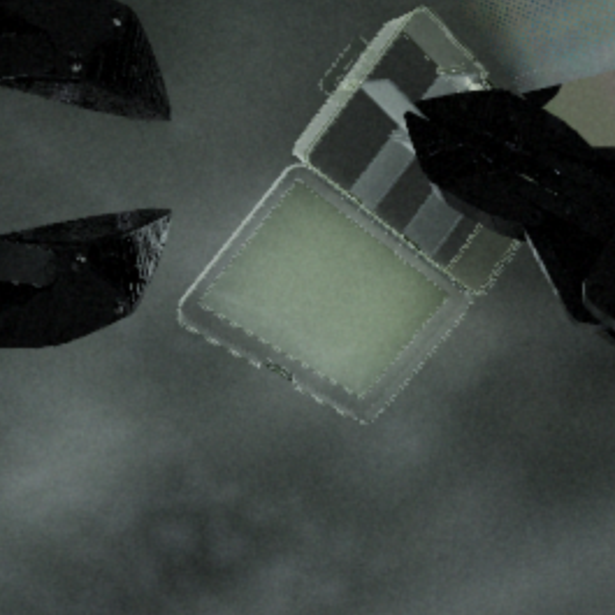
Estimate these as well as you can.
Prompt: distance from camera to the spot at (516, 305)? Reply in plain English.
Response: Estimated at 16 in.

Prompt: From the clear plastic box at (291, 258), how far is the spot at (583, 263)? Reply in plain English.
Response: Just about 7 in.

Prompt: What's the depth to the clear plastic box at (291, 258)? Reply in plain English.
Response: Approximately 13 in.

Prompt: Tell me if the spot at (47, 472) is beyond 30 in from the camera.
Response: No

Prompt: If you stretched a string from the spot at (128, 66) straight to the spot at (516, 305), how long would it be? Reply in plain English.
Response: About 14 in apart.

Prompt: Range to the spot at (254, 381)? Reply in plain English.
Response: The spot at (254, 381) sits about 15 in away.

